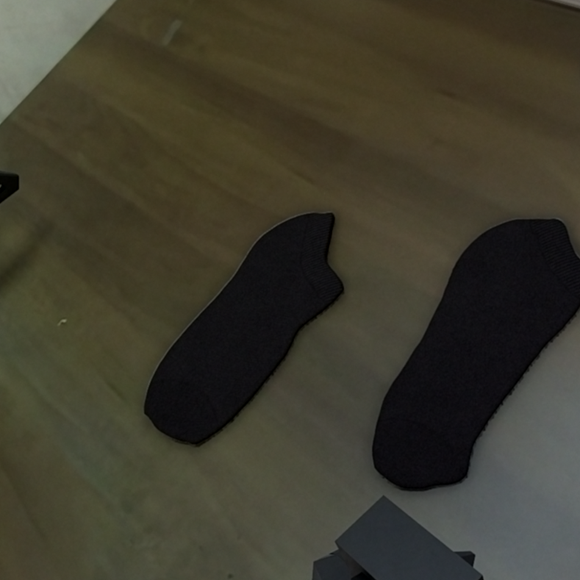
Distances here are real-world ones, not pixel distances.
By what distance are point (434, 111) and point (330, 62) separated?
120mm

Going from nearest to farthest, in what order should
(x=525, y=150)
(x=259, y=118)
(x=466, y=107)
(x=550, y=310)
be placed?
(x=550, y=310)
(x=525, y=150)
(x=466, y=107)
(x=259, y=118)

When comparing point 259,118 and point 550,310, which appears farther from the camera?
point 259,118

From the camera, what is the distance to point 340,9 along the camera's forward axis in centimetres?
69.1

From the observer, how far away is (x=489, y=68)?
0.589 m

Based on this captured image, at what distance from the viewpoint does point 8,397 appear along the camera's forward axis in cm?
62.0

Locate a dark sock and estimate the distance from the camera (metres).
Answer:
(244, 342), 0.548 metres

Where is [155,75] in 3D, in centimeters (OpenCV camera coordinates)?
(-12.9, -20.6, 75.0)

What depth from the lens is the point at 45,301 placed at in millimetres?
657

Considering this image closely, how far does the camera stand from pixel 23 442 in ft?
1.937

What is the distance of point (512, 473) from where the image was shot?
435 mm

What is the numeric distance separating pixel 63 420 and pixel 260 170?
251 millimetres

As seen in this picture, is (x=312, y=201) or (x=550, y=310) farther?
(x=312, y=201)

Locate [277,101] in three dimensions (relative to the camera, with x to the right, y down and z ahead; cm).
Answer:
(-1.1, -16.1, 66.4)

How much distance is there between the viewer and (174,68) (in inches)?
29.26

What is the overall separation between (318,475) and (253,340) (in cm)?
11.2

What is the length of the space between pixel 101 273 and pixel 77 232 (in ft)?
0.196

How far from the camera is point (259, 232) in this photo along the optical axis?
1.969ft
